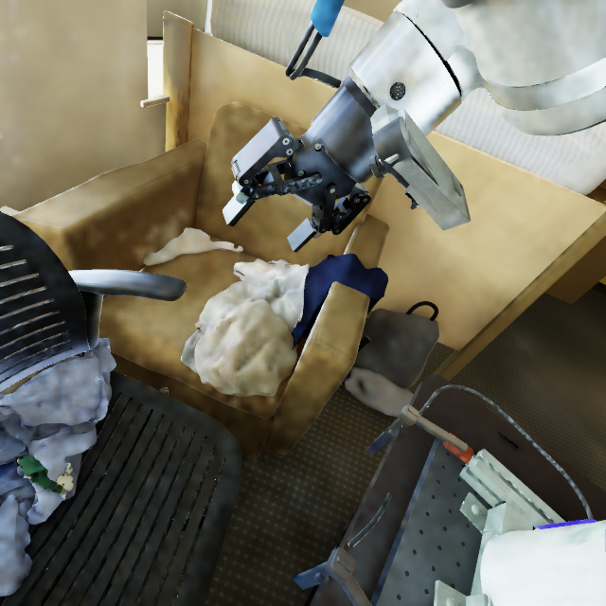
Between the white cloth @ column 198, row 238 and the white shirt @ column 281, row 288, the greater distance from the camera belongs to the white cloth.
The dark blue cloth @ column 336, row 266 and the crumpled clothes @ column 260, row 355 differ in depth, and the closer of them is the crumpled clothes.
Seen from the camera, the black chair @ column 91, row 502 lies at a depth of 599 mm.
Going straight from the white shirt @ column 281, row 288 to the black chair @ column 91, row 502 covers 623 mm.
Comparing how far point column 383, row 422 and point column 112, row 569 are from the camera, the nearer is point column 112, row 569.
